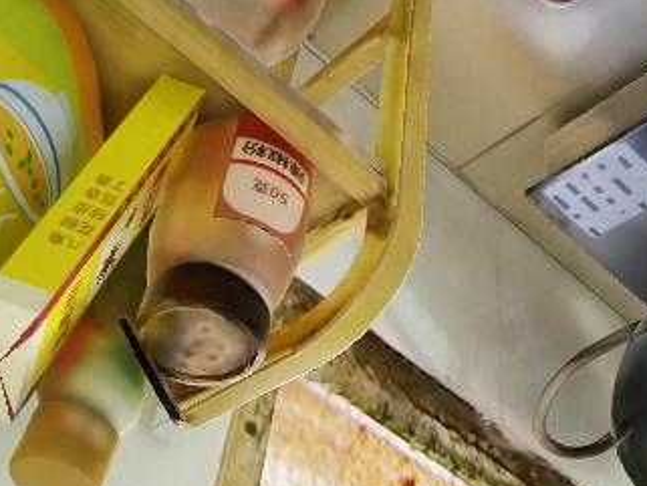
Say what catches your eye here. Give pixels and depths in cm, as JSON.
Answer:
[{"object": "yellow seasoning box", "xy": [15, 327], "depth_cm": 27.5}]

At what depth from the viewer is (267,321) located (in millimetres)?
313

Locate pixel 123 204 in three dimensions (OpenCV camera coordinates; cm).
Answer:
(-7.1, -1.4, 31.1)

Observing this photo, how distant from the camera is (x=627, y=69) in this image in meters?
0.669

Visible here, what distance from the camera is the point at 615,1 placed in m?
0.632

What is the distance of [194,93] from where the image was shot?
35.4 cm

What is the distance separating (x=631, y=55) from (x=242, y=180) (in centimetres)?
43.0

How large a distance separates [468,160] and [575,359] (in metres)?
0.271

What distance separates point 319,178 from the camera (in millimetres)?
384

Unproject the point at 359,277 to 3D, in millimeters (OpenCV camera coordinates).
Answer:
(13, 13, 342)

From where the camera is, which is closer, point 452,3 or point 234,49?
point 234,49

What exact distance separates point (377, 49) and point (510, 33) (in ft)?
0.669

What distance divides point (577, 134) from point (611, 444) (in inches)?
8.97

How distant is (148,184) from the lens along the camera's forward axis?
337 mm

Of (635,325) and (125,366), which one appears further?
(635,325)

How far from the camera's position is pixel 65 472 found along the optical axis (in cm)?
29.5

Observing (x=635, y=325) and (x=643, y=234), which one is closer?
(x=635, y=325)

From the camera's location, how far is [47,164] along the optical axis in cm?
32.8
